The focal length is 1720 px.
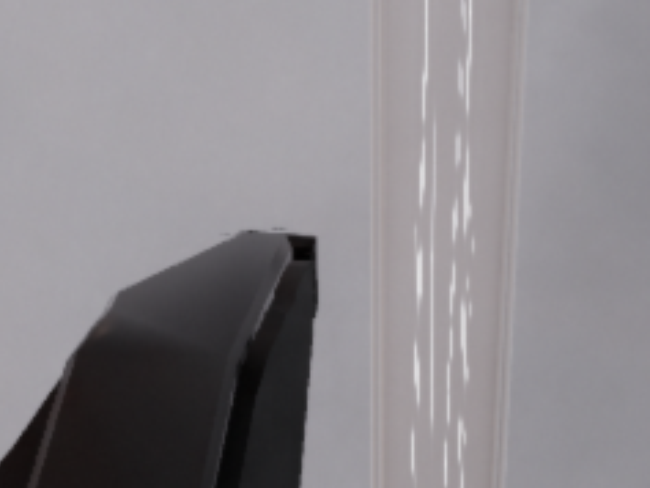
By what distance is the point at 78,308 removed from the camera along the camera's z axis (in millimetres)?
166

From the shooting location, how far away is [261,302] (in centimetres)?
8.8

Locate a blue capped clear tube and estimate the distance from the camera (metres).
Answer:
(423, 182), 0.138 metres

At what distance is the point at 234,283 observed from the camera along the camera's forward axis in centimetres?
9.1

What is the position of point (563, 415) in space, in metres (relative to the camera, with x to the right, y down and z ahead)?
(0.022, 0.016, 0.159)

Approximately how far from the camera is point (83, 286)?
165 millimetres

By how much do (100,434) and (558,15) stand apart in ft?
0.27

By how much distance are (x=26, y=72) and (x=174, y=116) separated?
14 millimetres

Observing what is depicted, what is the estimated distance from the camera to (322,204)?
0.513ft

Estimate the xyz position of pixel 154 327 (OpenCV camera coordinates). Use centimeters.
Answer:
(-0.8, 0.4, 8.1)

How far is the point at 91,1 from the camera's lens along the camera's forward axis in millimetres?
154

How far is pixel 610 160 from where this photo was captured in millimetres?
148

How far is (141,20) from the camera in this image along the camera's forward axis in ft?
0.50
